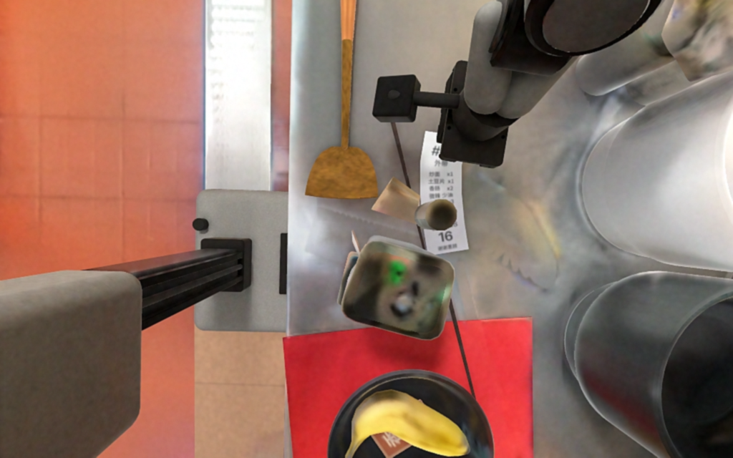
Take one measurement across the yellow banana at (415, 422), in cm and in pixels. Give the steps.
Actual size ≈ 13.3 cm
Edge pixels: (351, 423), (453, 422)
Apparent size = √((453 − 351)² + (423 − 422)²) = 102 px
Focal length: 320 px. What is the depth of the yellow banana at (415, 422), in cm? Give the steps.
Depth = focal length × actual size / apparent size = 320 × 13.3 / 102 = 41.7 cm
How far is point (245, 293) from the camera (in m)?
1.05
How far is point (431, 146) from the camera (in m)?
0.44
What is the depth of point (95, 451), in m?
0.28
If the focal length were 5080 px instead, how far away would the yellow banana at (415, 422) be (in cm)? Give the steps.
Depth = focal length × actual size / apparent size = 5080 × 13.3 / 102 = 662.4 cm
